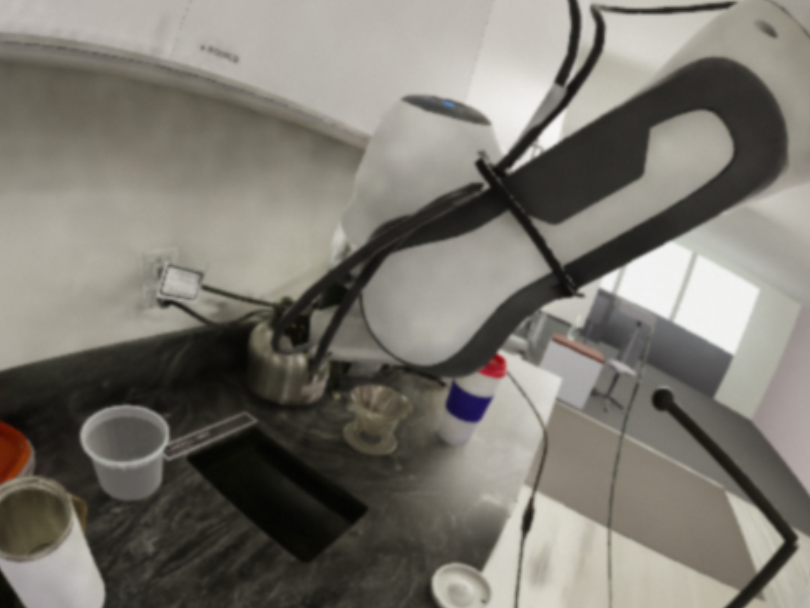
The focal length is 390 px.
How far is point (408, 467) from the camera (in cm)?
63.7
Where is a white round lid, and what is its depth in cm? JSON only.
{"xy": [460, 589], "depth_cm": 41.0}
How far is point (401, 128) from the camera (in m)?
0.23
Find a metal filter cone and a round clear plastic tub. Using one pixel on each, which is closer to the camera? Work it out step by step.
Metal filter cone: pixel (368, 403), depth: about 68.9 cm
Round clear plastic tub: pixel (131, 459), depth: about 45.8 cm
Comparison: 45.8 < 68.9
Answer: round clear plastic tub
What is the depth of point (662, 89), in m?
0.10
